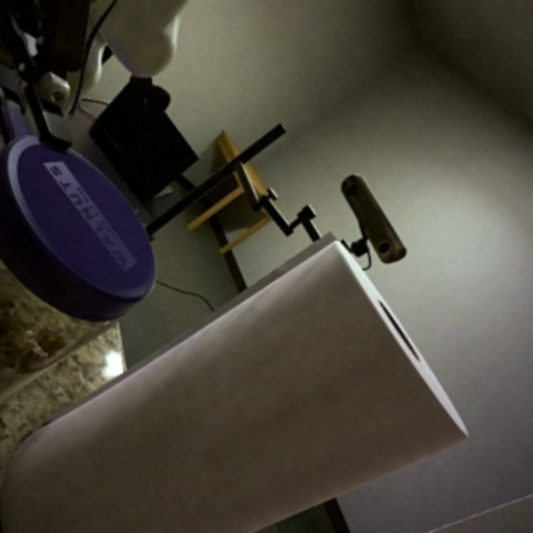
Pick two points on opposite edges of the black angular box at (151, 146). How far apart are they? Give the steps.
Real span ≈ 33.8 cm
Endpoints: (115, 97), (175, 178)
Span in pixels = √((175 − 115)² + (178 − 97)²) = 101 px
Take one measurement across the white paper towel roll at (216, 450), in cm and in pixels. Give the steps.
Real span ≈ 14.4 cm
Endpoints: (152, 353), (267, 526)
Span in pixels = √((267 − 152)² + (526 − 353)²) = 208 px
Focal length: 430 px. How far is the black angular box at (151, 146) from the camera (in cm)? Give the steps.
Depth = focal length × real span / span in pixels = 430 × 33.8 / 101 = 143.9 cm
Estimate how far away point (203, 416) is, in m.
0.232
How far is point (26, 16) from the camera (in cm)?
26.3
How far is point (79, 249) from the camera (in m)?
0.220
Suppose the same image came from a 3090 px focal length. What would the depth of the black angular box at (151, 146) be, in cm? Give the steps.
Depth = focal length × real span / span in pixels = 3090 × 33.8 / 101 = 1034.1 cm
